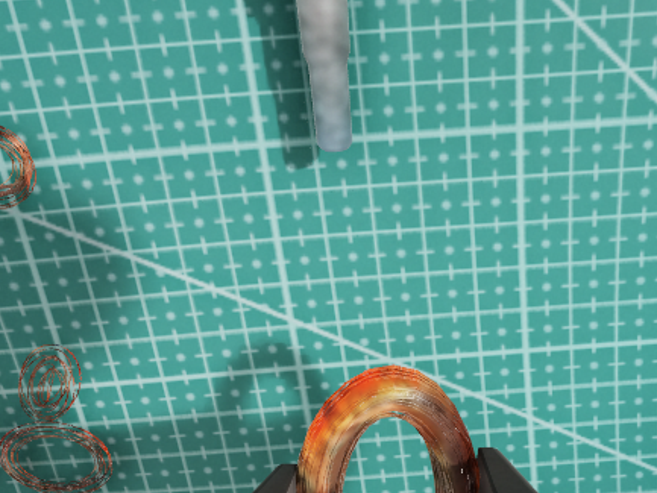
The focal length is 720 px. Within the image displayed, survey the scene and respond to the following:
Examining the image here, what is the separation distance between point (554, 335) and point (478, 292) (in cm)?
2.1

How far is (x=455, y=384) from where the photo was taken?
0.534 feet

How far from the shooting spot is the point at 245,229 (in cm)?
15.5

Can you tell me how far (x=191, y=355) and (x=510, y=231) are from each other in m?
0.08

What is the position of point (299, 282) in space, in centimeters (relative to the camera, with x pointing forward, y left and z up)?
(15.8, 0.6, -0.8)

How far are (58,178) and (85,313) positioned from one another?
30 mm

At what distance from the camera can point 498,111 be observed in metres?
0.14

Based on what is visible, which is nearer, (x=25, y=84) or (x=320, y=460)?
(x=320, y=460)

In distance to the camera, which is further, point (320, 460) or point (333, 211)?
point (333, 211)

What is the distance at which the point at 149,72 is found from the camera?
0.14 metres

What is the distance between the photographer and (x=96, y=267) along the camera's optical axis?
0.16 m

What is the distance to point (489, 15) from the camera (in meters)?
0.13

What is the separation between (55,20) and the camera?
0.14 metres

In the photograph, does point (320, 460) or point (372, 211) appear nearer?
point (320, 460)

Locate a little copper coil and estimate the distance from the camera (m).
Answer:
(23, 182), 0.151 m

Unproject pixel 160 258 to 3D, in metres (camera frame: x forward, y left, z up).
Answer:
(0.158, 0.035, -0.003)

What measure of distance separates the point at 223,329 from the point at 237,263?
0.02 m

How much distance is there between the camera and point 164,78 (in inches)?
5.65
